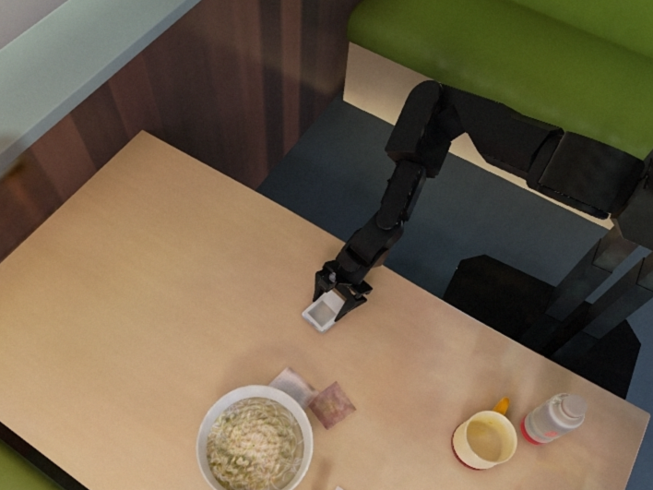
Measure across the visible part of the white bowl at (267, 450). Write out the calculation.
Real size ≈ 20.7 cm
Endpoints: (196, 444), (313, 444)
Size in the image = 313 − 196 = 117 px
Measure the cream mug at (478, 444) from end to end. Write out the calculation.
Real size ≈ 11.9 cm
Endpoints: (458, 456), (512, 425)
Size in the image = √((512 − 458)² + (456 − 425)²) = 62 px
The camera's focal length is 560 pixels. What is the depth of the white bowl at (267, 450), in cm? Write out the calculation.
Distance = focal length × real size ÷ size in the image = 560 × 20.7 ÷ 117 = 99.1 cm
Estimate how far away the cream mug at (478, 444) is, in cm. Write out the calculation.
Distance = focal length × real size ÷ size in the image = 560 × 11.9 ÷ 62 = 107.5 cm
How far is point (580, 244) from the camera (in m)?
2.211
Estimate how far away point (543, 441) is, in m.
1.066
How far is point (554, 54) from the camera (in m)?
2.063
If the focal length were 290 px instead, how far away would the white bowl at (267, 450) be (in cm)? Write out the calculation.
Distance = focal length × real size ÷ size in the image = 290 × 20.7 ÷ 117 = 51.3 cm
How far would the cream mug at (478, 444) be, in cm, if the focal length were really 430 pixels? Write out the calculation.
Distance = focal length × real size ÷ size in the image = 430 × 11.9 ÷ 62 = 82.5 cm
